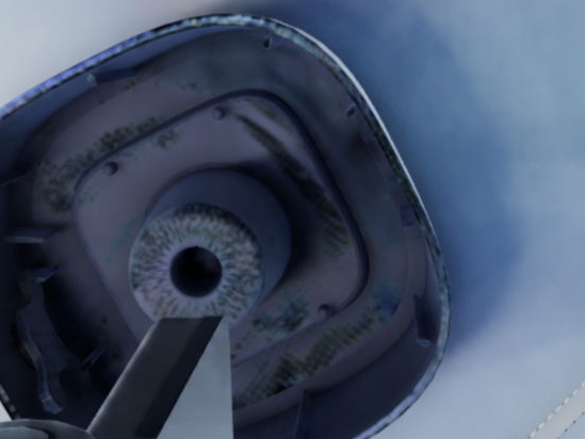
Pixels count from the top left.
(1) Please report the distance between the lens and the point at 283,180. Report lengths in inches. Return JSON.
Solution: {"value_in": 10.5}
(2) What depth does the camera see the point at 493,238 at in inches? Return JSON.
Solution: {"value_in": 10.7}
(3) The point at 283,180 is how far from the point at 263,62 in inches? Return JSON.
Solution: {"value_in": 0.9}
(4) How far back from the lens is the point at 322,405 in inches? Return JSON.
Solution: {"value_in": 10.5}
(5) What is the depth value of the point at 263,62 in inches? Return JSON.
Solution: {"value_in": 10.5}
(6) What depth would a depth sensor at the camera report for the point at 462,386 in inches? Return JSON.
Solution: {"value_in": 10.9}
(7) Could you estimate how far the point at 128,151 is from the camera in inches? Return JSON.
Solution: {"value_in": 10.5}
